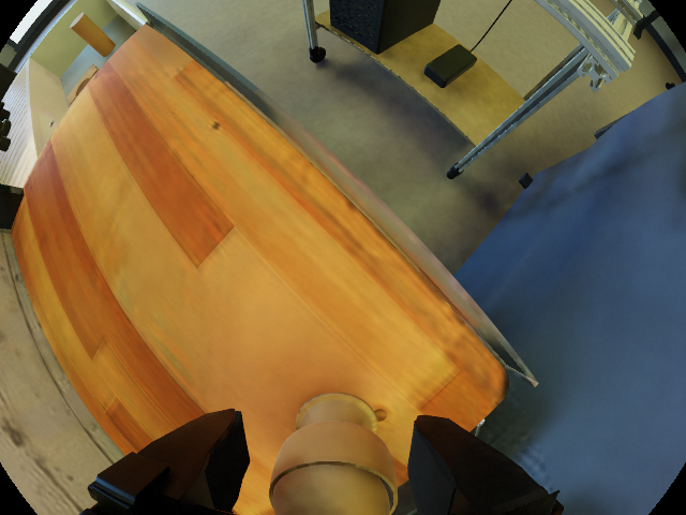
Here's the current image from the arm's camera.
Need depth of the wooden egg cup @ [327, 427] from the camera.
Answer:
89 millimetres.
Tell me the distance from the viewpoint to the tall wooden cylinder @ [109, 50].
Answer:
225 millimetres.
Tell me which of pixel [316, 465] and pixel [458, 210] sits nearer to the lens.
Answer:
Pixel [316, 465].
